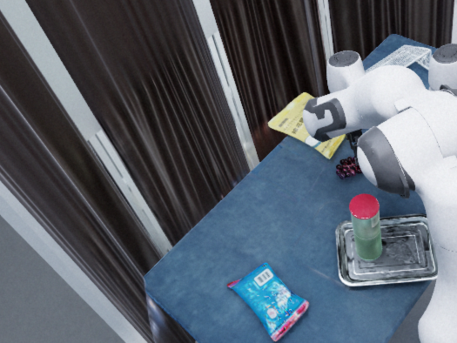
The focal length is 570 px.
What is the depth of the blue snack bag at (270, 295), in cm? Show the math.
Physical size: about 10.1 cm
Endpoints: (253, 311), (285, 284)
Apparent size = sqrt((285 - 253)^2 + (311 - 284)^2) = 42 px
Depth = focal length * physical size / apparent size = 570 * 10.1 / 42 = 137.1 cm
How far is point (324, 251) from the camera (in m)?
1.484
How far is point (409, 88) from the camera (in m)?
0.912
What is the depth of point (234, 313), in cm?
141.5
